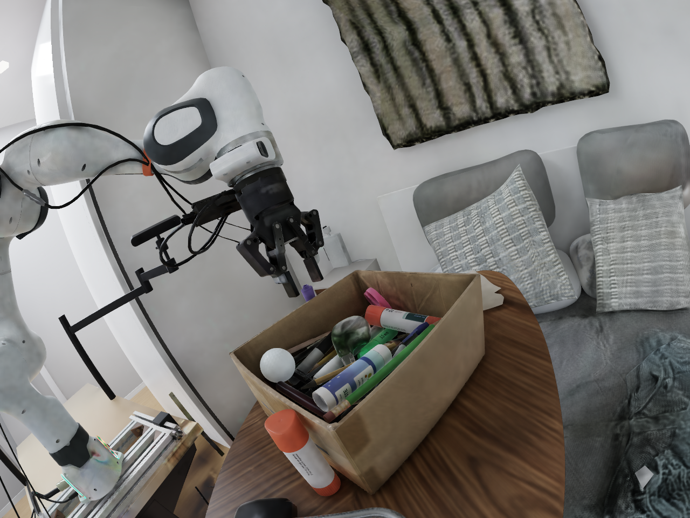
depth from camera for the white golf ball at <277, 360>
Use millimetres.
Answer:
321 millimeters
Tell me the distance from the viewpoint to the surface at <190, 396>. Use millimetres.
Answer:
1341 millimeters
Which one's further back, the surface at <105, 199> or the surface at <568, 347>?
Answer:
the surface at <105, 199>
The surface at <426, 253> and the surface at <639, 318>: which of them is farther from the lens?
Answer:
the surface at <426, 253>
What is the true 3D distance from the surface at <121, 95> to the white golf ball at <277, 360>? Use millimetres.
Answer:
1827 millimeters
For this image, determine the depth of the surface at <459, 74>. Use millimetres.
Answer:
1113 millimeters
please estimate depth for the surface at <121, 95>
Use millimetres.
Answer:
1202 millimeters
